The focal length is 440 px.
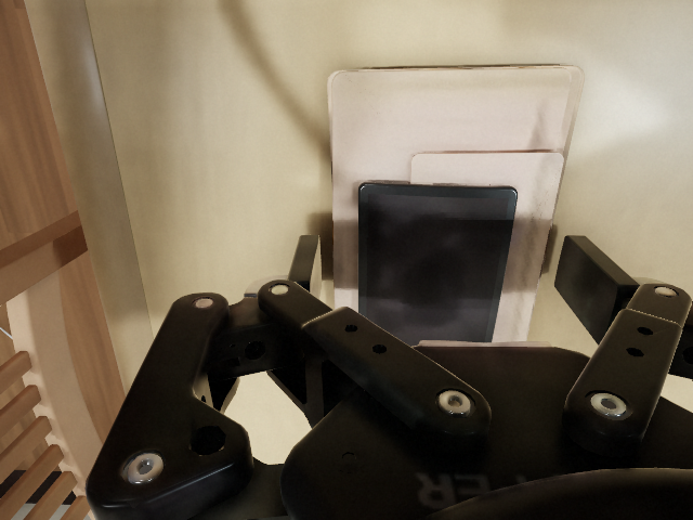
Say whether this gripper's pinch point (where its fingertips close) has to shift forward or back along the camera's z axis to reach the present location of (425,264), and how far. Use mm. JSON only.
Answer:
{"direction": "back", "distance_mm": 19}

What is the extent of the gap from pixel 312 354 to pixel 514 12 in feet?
0.381

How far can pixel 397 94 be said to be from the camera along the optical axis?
13.5cm

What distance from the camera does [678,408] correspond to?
0.083m

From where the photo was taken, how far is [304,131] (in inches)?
5.88

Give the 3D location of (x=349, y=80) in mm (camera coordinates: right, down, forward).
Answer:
(1, -54, 134)

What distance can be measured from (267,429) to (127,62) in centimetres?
16.3

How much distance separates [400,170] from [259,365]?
75mm

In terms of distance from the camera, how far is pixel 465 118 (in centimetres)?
13.7

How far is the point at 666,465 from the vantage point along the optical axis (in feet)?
0.234

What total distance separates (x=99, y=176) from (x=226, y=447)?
4.90 inches

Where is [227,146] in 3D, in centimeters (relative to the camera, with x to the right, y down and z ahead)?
(-4.1, -3.9, 15.2)

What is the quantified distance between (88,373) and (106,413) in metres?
0.146

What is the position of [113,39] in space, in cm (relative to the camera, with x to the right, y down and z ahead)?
(-7.2, -6.8, 13.8)

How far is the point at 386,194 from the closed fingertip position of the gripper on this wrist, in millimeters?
38

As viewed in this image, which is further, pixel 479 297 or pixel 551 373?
pixel 479 297

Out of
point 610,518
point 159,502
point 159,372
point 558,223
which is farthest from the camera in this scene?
point 558,223

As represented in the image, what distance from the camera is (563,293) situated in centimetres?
15.5

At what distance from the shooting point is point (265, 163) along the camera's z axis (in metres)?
0.154

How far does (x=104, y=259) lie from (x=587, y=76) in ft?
0.599

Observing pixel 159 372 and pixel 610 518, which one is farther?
pixel 159 372

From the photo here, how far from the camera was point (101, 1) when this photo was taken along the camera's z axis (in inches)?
5.25

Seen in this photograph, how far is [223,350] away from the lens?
113 millimetres

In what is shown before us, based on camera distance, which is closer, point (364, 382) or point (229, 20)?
point (364, 382)

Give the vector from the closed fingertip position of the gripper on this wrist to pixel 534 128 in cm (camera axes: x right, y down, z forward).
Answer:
(2.5, -3.5, -3.3)

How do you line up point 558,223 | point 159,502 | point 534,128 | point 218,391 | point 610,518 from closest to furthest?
point 610,518, point 159,502, point 218,391, point 534,128, point 558,223

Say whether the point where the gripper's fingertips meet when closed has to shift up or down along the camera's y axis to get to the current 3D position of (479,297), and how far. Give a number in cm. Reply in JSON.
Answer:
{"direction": "down", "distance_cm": 1.9}
